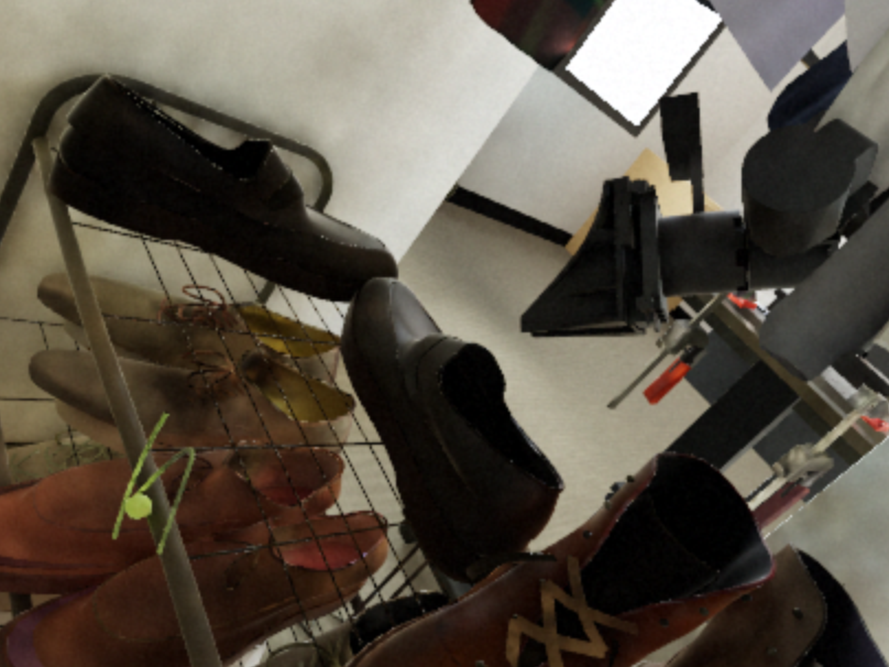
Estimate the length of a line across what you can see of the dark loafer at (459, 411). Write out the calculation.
Physical size: about 10.8 cm
Edges: (387, 452), (505, 386)
Apparent size = sqrt((505 - 387)^2 + (452 - 386)^2) = 135 px
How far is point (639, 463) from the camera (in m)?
2.20
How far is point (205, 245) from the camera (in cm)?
55.5
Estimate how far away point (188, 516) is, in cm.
52.0
